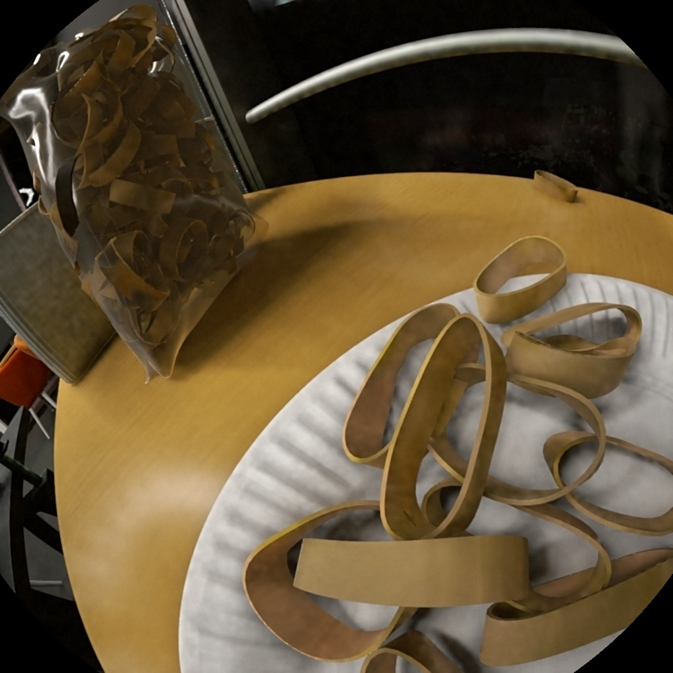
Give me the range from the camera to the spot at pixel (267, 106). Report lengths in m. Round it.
about 0.41 meters
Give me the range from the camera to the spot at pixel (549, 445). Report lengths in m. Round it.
about 0.06 meters
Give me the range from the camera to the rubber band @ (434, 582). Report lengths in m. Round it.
about 0.03 meters
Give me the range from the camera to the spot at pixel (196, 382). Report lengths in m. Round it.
about 0.14 meters
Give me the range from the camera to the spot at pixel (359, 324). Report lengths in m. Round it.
about 0.13 meters
